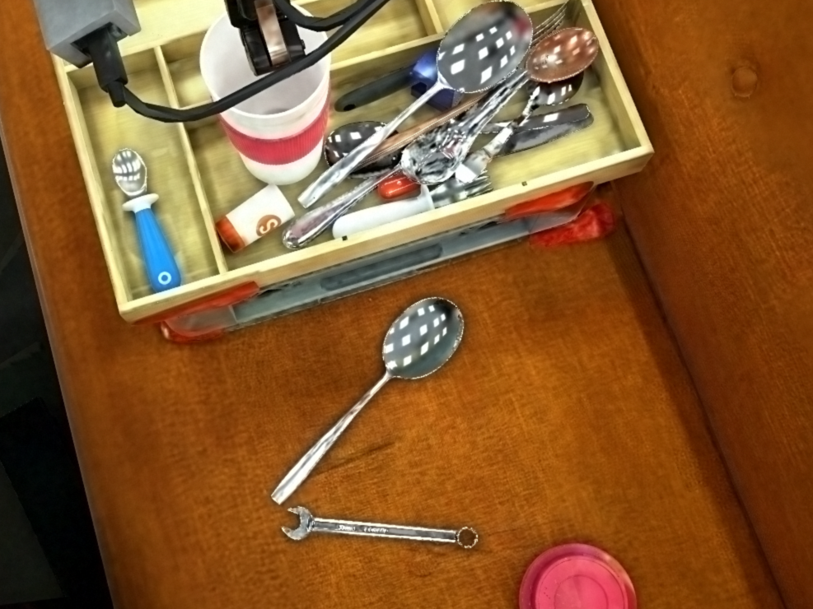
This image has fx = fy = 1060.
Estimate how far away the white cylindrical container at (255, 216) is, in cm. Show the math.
True size ≈ 6.0 cm
Edges: (222, 239), (284, 198)
Apparent size = √((284 - 222)² + (239 - 198)²) = 74 px
Depth = focal length · true size / apparent size = 1060 · 6.0 / 74 = 85.9 cm
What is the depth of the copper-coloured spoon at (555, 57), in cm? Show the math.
True size ≈ 6.2 cm
Edges: (528, 71), (597, 37)
Apparent size = √((597 - 528)² + (71 - 37)²) = 77 px
Depth = focal length · true size / apparent size = 1060 · 6.2 / 77 = 85.4 cm
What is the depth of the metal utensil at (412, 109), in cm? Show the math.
True size ≈ 23.7 cm
Edges: (302, 206), (525, 11)
Apparent size = √((525 - 302)² + (206 - 11)²) = 296 px
Depth = focal length · true size / apparent size = 1060 · 23.7 / 296 = 84.9 cm
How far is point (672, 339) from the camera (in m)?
0.972
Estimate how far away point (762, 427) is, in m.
0.852
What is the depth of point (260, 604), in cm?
90.9
